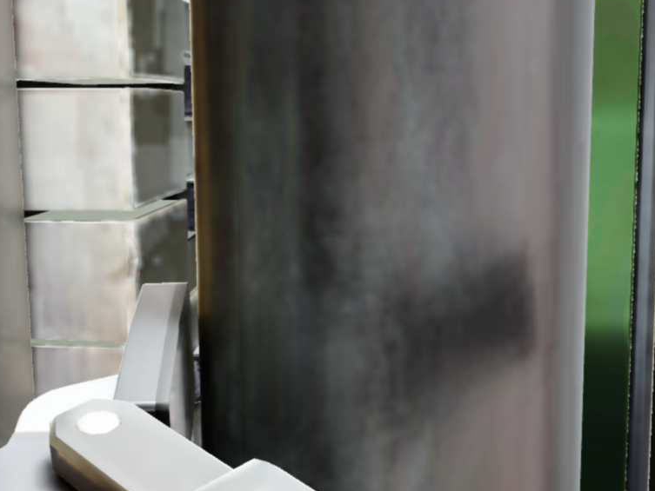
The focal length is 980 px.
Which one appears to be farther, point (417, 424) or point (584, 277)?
point (584, 277)

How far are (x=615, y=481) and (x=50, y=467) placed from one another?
0.407 metres

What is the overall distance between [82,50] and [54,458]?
8.9 centimetres

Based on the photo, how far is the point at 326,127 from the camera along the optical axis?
0.134 metres

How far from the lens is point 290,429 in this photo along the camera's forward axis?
14.0 cm

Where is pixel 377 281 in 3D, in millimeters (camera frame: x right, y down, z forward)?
(7, 5, 139)

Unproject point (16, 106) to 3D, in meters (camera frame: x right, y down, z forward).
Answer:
(-0.055, -0.025, 0.173)

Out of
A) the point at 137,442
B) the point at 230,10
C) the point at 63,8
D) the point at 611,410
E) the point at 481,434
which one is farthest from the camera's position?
the point at 611,410

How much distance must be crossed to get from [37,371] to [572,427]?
3.86 inches

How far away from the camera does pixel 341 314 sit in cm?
13.8

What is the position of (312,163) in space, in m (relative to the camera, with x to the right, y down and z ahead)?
(-0.002, -0.011, 0.134)

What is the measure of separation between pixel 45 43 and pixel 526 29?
0.084 m

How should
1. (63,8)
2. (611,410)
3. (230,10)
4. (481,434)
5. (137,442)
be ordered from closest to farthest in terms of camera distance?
(137,442)
(230,10)
(481,434)
(63,8)
(611,410)

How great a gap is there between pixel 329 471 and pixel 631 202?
1.126 feet

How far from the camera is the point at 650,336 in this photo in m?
0.464

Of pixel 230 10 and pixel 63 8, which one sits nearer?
pixel 230 10

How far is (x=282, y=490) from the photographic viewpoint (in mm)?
92

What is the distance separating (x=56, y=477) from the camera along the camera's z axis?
110 millimetres

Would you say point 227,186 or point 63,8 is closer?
point 227,186

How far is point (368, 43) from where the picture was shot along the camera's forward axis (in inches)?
5.27

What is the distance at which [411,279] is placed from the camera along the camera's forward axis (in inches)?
5.56

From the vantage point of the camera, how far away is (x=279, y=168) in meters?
0.134
